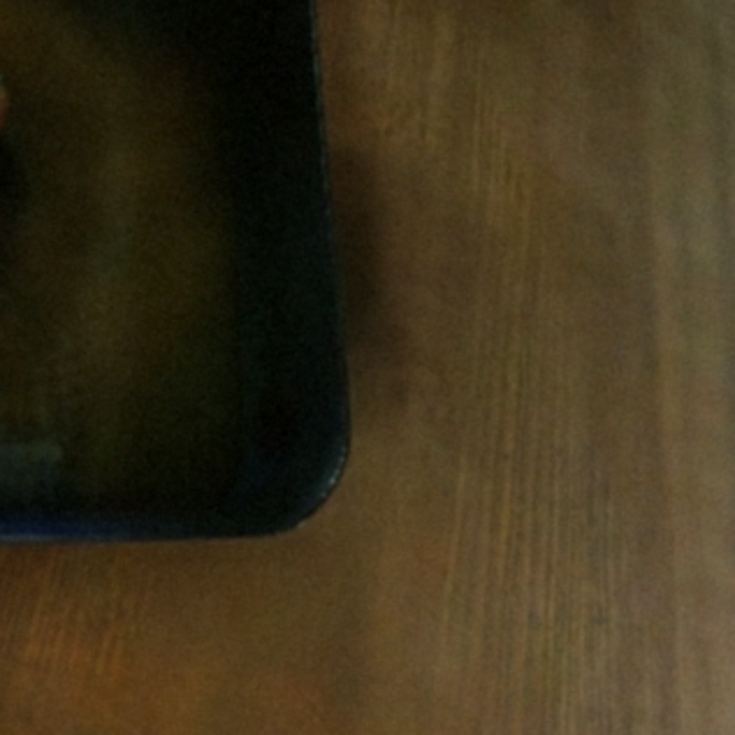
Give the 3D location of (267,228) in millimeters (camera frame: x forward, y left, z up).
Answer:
(219, 28, 38)

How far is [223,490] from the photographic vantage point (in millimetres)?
211

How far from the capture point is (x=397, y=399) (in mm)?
291

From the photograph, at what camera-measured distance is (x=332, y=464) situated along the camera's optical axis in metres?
0.189

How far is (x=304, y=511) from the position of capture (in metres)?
0.182

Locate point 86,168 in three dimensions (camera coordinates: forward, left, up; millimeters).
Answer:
(209, 76, 54)

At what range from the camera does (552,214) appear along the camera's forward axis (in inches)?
14.06

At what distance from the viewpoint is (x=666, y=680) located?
1.078 feet

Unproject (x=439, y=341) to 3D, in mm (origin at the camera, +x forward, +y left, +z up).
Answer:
(307, -24, 12)

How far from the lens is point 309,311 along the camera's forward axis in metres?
0.203

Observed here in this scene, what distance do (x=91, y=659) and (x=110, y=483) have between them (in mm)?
53

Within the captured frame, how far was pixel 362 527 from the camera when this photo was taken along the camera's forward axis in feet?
0.896

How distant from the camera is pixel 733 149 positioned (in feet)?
1.465
